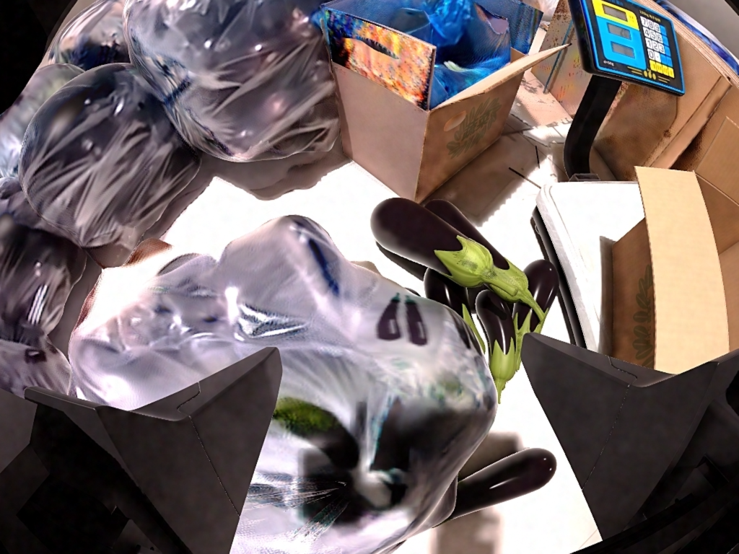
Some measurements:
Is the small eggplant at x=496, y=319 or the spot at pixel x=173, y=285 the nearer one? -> The spot at pixel x=173, y=285
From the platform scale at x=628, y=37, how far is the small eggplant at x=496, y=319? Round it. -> About 48 cm
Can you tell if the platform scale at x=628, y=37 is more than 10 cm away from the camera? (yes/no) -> Yes
